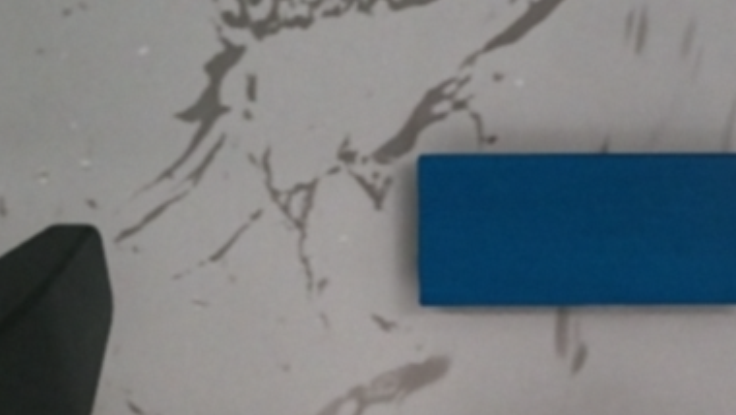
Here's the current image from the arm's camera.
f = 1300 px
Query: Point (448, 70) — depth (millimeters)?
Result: 175mm
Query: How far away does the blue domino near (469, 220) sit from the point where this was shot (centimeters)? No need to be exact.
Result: 17cm
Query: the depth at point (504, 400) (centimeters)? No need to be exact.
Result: 17cm
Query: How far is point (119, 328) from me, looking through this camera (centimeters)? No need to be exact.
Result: 18cm
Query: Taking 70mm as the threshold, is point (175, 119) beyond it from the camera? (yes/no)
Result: yes
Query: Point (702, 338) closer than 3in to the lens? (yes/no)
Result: no
